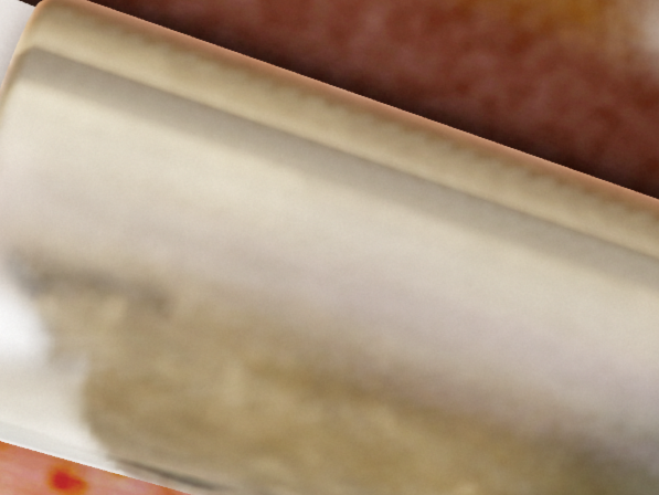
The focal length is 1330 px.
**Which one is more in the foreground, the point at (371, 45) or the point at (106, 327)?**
the point at (106, 327)

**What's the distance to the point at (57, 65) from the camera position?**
8.0 centimeters

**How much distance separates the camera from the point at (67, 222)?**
7.7 centimeters

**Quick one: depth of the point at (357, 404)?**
8.1 centimeters

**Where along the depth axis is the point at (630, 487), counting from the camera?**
8.3 centimeters

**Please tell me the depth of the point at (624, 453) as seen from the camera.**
8.3 centimeters

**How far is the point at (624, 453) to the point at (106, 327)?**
3.3 centimeters

